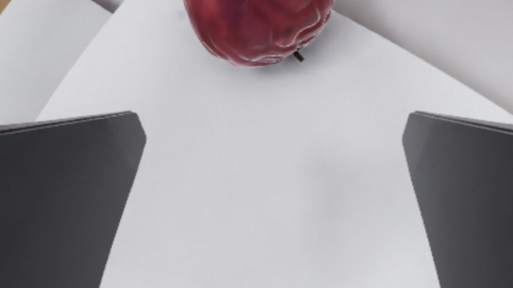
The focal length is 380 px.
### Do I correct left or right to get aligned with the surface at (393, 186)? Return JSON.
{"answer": "right"}

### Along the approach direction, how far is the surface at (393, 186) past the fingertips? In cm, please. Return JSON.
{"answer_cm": 2.7}

